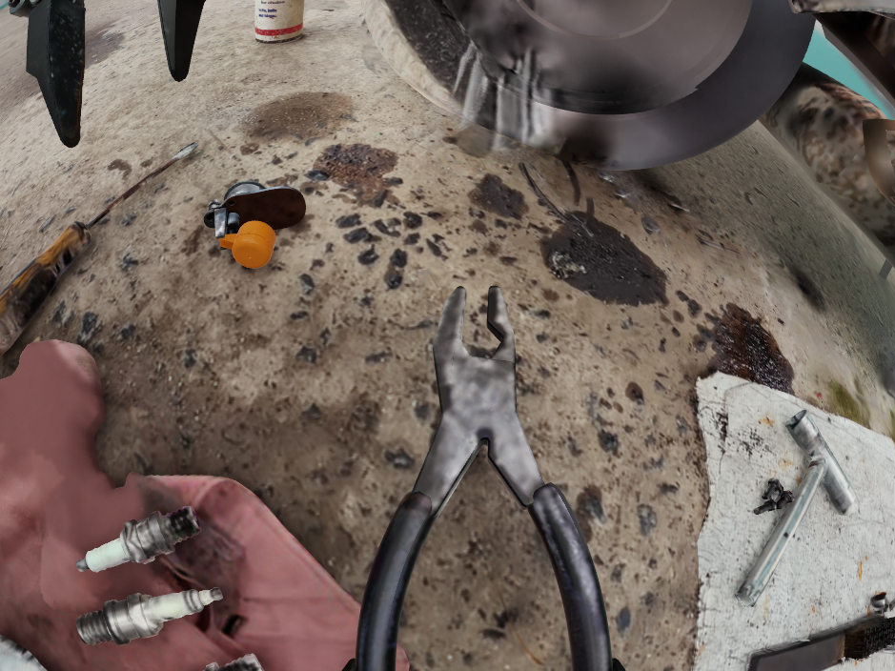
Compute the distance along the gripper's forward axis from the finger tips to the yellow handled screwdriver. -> 3.9 inches.
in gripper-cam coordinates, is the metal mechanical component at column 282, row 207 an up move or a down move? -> Should be up.
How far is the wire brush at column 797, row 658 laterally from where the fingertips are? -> My estimate is 9.0 inches right.
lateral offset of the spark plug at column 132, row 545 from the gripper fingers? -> I'd say 6.0 inches left.
